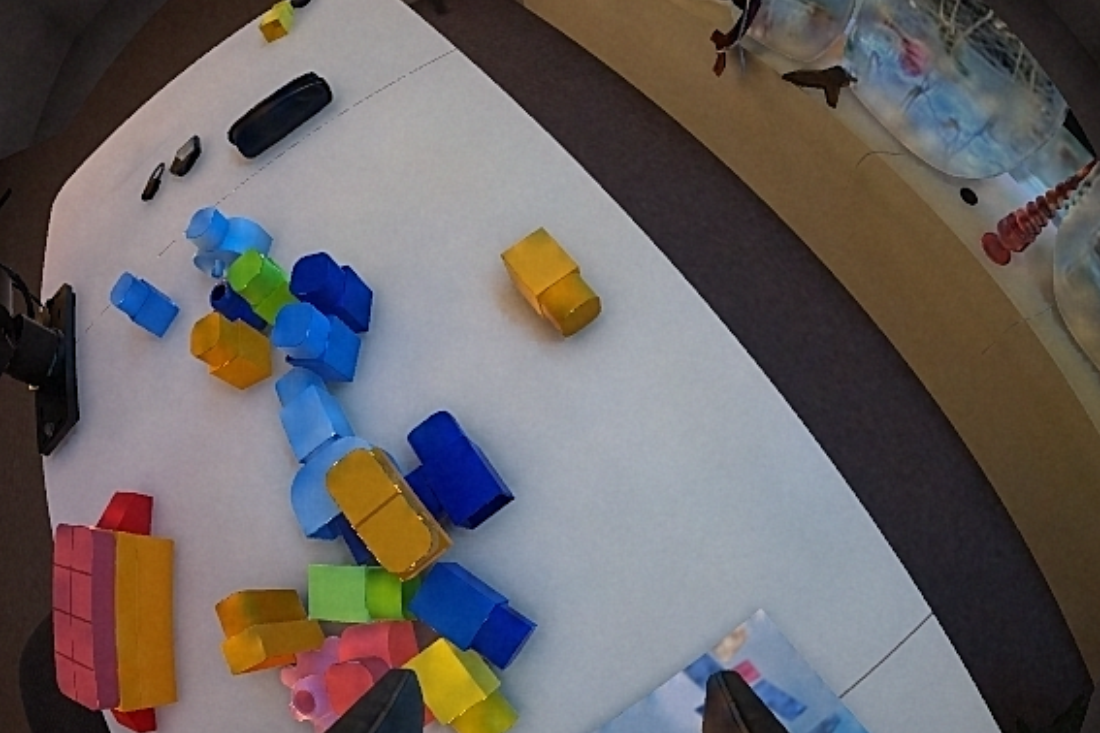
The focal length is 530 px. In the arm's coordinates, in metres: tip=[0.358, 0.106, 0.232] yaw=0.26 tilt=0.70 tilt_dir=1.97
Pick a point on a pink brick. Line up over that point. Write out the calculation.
Pink brick: pixel (99, 596)
Going straight down, the gripper lands at: (606, 609)
Error right in the image ≈ -0.317 m
Error up in the image ≈ -0.031 m, ignoring height (the point only appears above the landing spot because of the viewpoint)
Image right, in the arm's axes = (cos(yaw), sin(yaw)) = (cos(0.26), sin(0.26)) = (0.966, 0.257)
Image up, in the arm's axes = (-sin(yaw), cos(yaw)) = (-0.257, 0.966)
Move = error right × image right + error up × image up = -0.317 × (0.966, 0.257) + (-0.031) × (-0.257, 0.966) = (-0.298, -0.111) m
Goal = tip + move = (0.358, 0.106) + (-0.298, -0.111) = (0.060, -0.005) m
Length of the move = √((-0.298)² + (-0.111)²) = 0.318 m
Lined up to begin with (within 0.02 m)? 0.318 ≥ 0.02, so no
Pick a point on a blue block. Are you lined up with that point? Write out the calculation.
Blue block: pixel (485, 619)
Going straight down, the gripper lands at: (606, 609)
Error right in the image ≈ -0.058 m
Error up in the image ≈ -0.004 m
Image right, in the arm's axes = (cos(yaw), sin(yaw)) = (cos(0.26), sin(0.26)) = (0.966, 0.257)
Image up, in the arm's axes = (-sin(yaw), cos(yaw)) = (-0.257, 0.966)
Move = error right × image right + error up × image up = -0.058 × (0.966, 0.257) + (-0.004) × (-0.257, 0.966) = (-0.055, -0.019) m
Goal = tip + move = (0.358, 0.106) + (-0.055, -0.019) = (0.303, 0.087) m
Length of the move = √((-0.055)² + (-0.019)²) = 0.058 m
Lined up (within 0.02 m)? 0.058 ≥ 0.02, so no
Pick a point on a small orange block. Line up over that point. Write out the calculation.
Small orange block: pixel (222, 336)
Going straight down, the gripper lands at: (606, 609)
Error right in the image ≈ -0.239 m
Error up in the image ≈ 0.146 m
Image right, in the arm's axes = (cos(yaw), sin(yaw)) = (cos(0.26), sin(0.26)) = (0.966, 0.257)
Image up, in the arm's axes = (-sin(yaw), cos(yaw)) = (-0.257, 0.966)
Move = error right × image right + error up × image up = -0.239 × (0.966, 0.257) + 0.146 × (-0.257, 0.966) = (-0.268, 0.080) m
Goal = tip + move = (0.358, 0.106) + (-0.268, 0.080) = (0.090, 0.186) m
Length of the move = √((-0.268)² + 0.080²) = 0.280 m
Lined up to begin with (within 0.02 m)? 0.280 ≥ 0.02, so no
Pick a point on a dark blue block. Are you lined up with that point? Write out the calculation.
Dark blue block: pixel (338, 282)
Going straight down, the gripper lands at: (606, 609)
Error right in the image ≈ -0.161 m
Error up in the image ≈ 0.181 m
Image right, in the arm's axes = (cos(yaw), sin(yaw)) = (cos(0.26), sin(0.26)) = (0.966, 0.257)
Image up, in the arm's axes = (-sin(yaw), cos(yaw)) = (-0.257, 0.966)
Move = error right × image right + error up × image up = -0.161 × (0.966, 0.257) + 0.181 × (-0.257, 0.966) = (-0.202, 0.133) m
Goal = tip + move = (0.358, 0.106) + (-0.202, 0.133) = (0.156, 0.239) m
Length of the move = √((-0.202)² + 0.133²) = 0.242 m
Lined up (within 0.02 m)? 0.242 ≥ 0.02, so no
